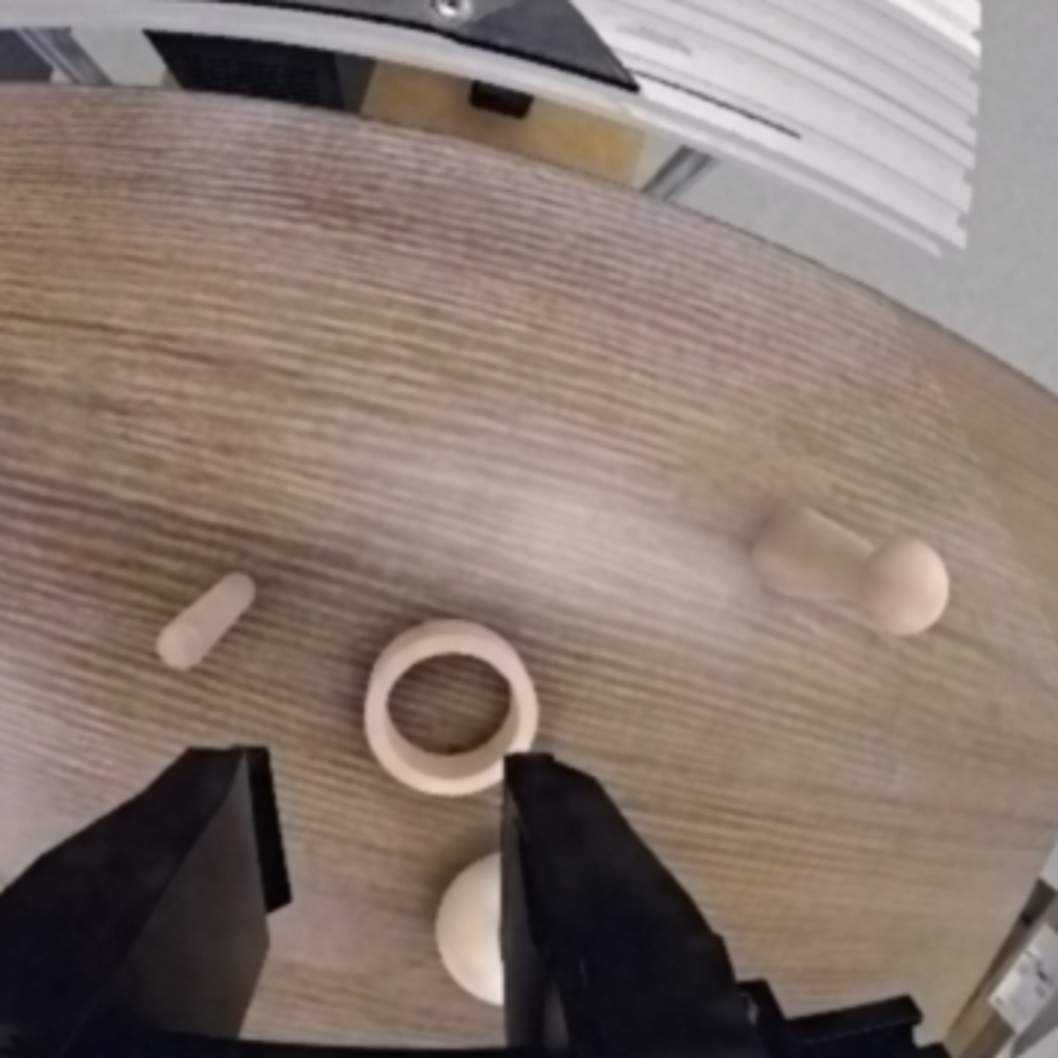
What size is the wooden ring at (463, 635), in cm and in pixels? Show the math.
Physical span ≈ 4.2 cm
Opposite edges: (450, 620), (450, 793)
Span in pixels = 793 − 620 = 173 px
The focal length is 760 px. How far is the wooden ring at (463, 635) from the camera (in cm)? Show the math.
Depth = focal length × physical span ÷ span in pixels = 760 × 4.2 ÷ 173 = 18.5 cm
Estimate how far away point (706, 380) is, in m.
0.17
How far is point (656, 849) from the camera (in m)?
0.20
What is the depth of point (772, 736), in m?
0.20
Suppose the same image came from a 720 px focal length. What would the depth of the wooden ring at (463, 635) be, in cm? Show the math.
Depth = focal length × physical span ÷ span in pixels = 720 × 4.2 ÷ 173 = 17.5 cm
